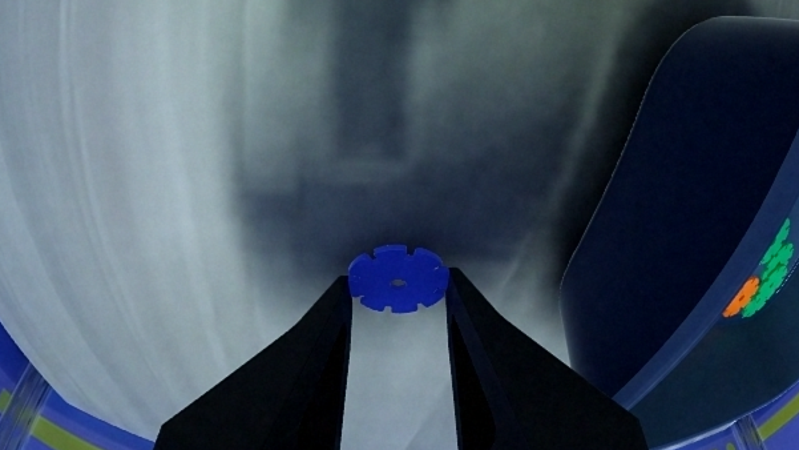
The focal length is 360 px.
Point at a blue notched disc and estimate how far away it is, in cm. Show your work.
Location: (392, 266)
Edge pixels: (348, 279), (448, 279)
Size in pixels = 448 - 348 = 100 px
True size ≈ 3.1 cm
Depth = focal length · true size / size in pixels = 360 · 3.1 / 100 = 11.2 cm
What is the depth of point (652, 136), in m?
0.08
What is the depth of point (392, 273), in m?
0.11
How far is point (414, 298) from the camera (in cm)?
11.5
